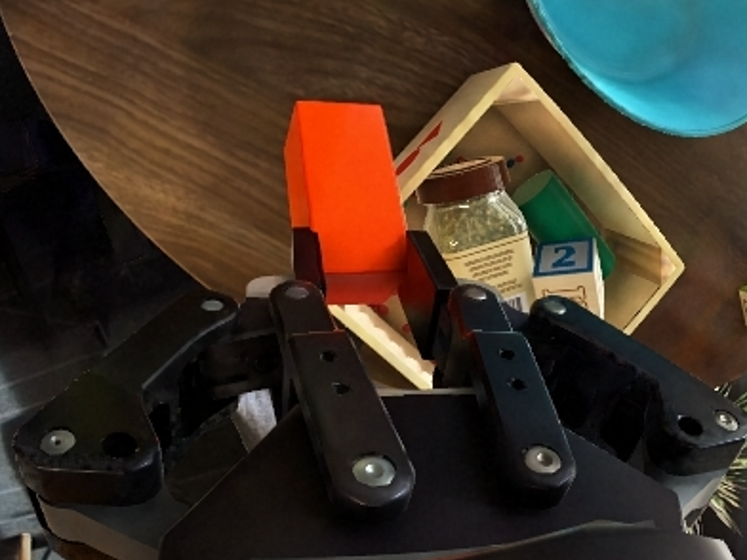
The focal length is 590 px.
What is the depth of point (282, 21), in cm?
27.7
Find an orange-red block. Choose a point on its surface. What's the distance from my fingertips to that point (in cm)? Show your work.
Where the fingertips would meet: pixel (357, 257), depth ~ 17.5 cm
Orange-red block: pixel (370, 212), depth ~ 17.0 cm
Ahead = object depth - fingertip depth = 17.0 - 17.5 = -0.5 cm
Right of the fingertips ~ 0.3 cm
Down from the fingertips ~ -1.3 cm
Straight-line distance = sqrt(ahead**2 + right**2 + down**2) = sqrt((-0.5)**2 + 0.3**2 + (-1.3)**2) = 1.4 cm
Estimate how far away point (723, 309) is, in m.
0.309
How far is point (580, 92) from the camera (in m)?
0.282
